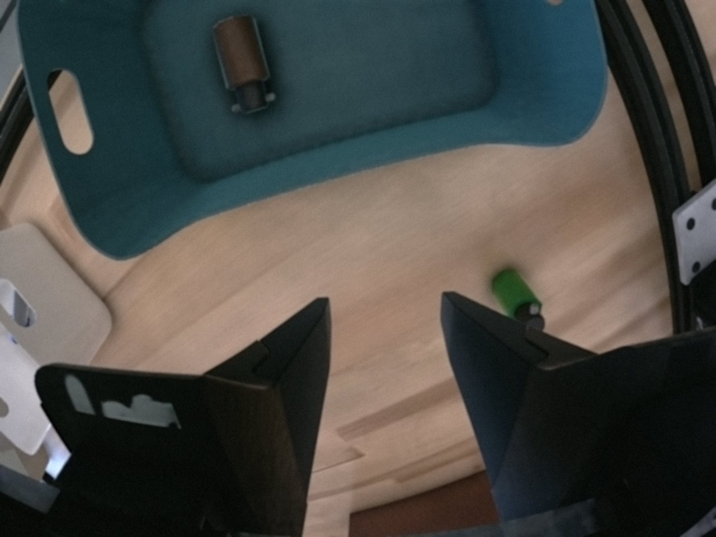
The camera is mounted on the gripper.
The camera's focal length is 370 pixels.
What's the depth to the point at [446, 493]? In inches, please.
11.7 in or so.
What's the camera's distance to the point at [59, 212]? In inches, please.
Roughly 7.9 in.
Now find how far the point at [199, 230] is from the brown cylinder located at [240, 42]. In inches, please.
I get 4.3 in.
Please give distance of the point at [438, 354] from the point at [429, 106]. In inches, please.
roughly 6.0 in
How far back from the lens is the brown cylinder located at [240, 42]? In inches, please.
Its depth is about 5.4 in.
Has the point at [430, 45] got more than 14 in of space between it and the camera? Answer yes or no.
no
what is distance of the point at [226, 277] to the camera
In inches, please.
8.5 in or so.
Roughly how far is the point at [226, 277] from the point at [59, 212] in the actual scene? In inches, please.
My estimate is 5.5 in.
